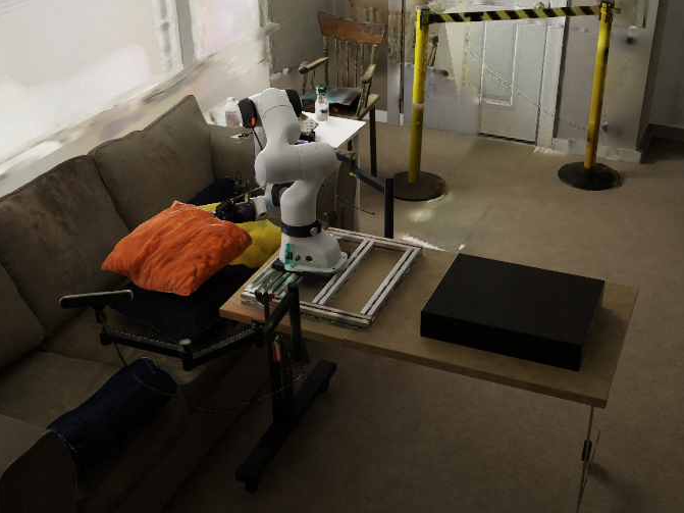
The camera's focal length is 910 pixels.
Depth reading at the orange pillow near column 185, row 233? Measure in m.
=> 3.06 m
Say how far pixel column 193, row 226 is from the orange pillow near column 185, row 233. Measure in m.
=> 0.04 m
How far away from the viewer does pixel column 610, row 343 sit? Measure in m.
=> 2.59 m
